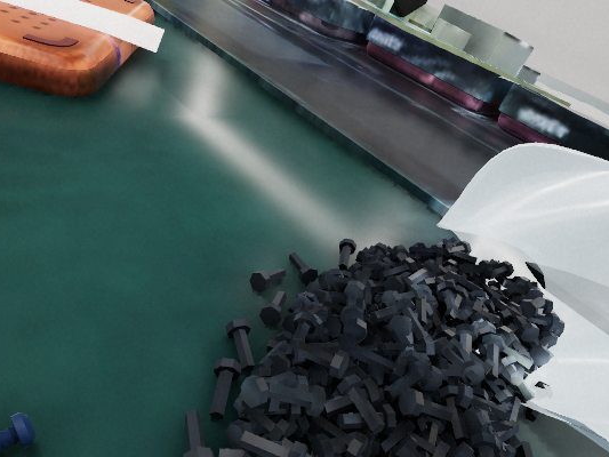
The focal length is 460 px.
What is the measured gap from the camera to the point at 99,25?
189mm

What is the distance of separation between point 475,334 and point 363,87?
232 mm

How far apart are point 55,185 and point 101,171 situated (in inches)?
0.54

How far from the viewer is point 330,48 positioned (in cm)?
38.4

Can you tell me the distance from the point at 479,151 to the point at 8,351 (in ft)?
0.832

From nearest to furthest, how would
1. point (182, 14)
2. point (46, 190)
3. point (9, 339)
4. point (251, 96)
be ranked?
point (9, 339), point (46, 190), point (251, 96), point (182, 14)

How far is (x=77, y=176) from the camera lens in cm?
12.4

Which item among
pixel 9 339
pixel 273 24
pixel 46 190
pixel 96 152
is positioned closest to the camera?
pixel 9 339

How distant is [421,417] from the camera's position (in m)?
0.083

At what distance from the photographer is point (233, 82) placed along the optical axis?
227 mm

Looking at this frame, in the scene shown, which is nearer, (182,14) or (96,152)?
(96,152)

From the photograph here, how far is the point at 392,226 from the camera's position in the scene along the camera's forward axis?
0.158m

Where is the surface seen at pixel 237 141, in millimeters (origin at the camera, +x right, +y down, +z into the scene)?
(-25, -33, 174)

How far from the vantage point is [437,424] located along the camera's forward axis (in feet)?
0.279

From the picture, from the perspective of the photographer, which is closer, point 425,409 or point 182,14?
point 425,409

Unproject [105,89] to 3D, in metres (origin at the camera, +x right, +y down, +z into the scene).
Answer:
(-0.073, -0.051, 0.173)

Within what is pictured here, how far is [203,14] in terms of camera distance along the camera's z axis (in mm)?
309

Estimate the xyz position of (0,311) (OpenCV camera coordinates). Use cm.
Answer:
(-5.4, 1.5, 8.4)

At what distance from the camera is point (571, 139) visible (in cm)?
32.0

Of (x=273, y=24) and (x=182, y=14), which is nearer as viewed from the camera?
(x=182, y=14)

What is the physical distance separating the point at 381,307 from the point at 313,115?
4.91 inches

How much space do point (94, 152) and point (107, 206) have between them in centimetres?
2.7
